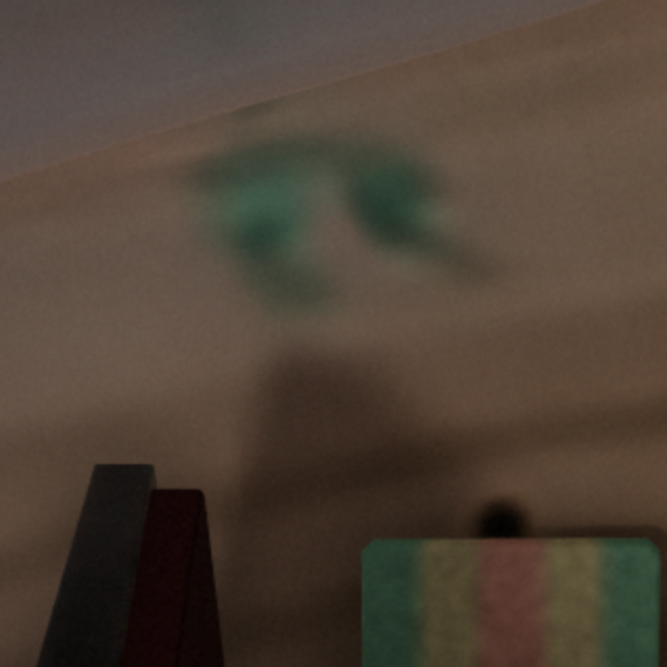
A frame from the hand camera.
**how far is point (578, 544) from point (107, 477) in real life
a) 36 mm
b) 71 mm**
a

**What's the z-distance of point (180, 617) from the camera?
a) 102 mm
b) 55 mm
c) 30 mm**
a

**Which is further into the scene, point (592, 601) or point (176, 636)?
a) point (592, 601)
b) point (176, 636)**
a

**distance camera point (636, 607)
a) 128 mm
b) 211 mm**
a

